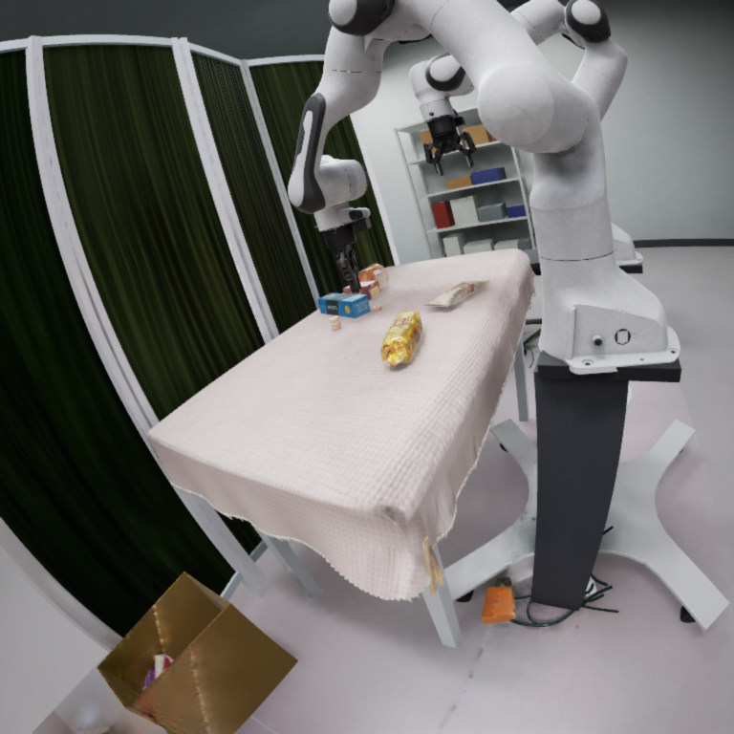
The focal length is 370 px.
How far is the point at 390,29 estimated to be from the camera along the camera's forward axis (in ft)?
1.30

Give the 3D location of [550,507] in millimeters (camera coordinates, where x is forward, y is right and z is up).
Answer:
(587, 341, -259)

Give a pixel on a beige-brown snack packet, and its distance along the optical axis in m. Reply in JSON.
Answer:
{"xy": [454, 294], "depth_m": 0.824}

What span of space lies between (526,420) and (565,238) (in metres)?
1.22

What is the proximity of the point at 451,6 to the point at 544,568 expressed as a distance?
1.04 m

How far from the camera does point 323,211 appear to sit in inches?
31.43

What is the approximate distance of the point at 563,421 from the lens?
49.6 centimetres

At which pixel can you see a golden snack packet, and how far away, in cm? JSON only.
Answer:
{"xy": [407, 326], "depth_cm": 65.9}

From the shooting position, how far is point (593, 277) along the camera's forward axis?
1.281 feet

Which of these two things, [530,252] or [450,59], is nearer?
[450,59]

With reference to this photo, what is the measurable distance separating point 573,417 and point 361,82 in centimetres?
66.6

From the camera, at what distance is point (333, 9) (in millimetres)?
360

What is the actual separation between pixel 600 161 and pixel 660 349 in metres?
0.26

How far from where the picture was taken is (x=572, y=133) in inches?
12.26

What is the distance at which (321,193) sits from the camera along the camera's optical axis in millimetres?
674

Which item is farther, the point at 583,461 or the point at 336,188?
the point at 336,188

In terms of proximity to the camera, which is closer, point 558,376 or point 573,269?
point 573,269

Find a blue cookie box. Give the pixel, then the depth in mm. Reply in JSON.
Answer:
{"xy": [331, 305], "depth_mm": 1035}

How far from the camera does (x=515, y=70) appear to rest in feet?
0.87

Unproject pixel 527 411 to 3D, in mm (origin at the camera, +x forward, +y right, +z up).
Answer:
(1437, 673, -187)
